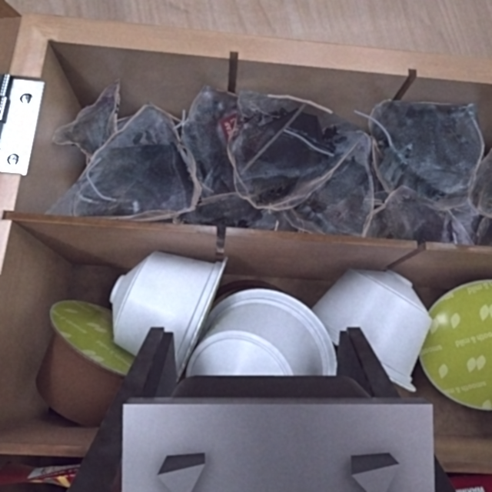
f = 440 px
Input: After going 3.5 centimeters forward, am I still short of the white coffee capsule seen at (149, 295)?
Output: No.
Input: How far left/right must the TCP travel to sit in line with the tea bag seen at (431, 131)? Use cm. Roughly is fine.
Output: Right: 7 centimeters.
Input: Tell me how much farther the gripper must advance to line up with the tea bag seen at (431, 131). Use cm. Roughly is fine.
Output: 7 centimeters.
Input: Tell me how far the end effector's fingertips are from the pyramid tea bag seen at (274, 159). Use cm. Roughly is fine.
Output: 7 centimeters.
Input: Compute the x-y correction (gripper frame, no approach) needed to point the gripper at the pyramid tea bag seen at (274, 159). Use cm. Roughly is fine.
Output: Right: 1 centimeter; up: 5 centimeters.
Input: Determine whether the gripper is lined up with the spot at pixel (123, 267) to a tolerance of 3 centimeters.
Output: No.
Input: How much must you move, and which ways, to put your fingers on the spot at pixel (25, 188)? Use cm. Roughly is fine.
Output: Left: 8 centimeters; up: 5 centimeters; forward: 3 centimeters.
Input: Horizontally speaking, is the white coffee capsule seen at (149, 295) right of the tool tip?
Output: No.
